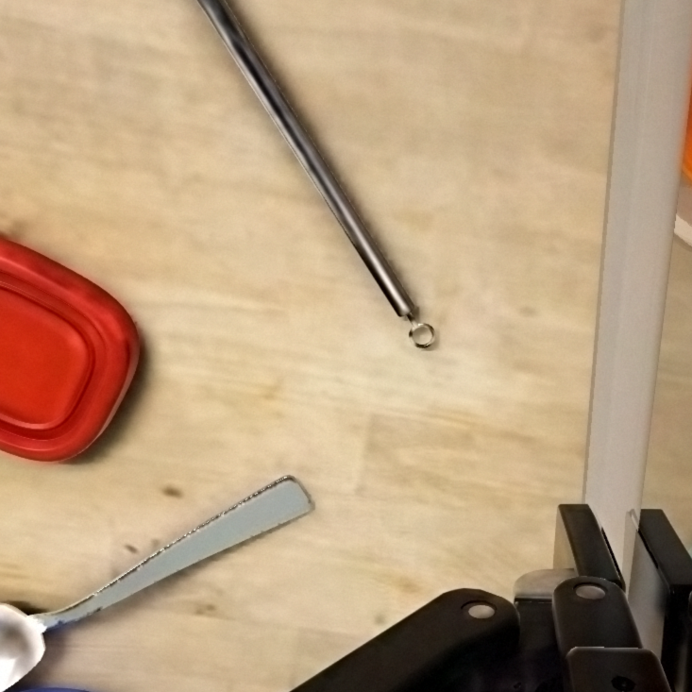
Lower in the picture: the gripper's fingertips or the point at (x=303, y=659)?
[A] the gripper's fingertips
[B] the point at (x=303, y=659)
B
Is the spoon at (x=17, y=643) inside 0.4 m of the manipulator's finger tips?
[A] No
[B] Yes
B
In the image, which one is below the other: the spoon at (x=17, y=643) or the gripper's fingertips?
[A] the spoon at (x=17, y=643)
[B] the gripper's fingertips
A
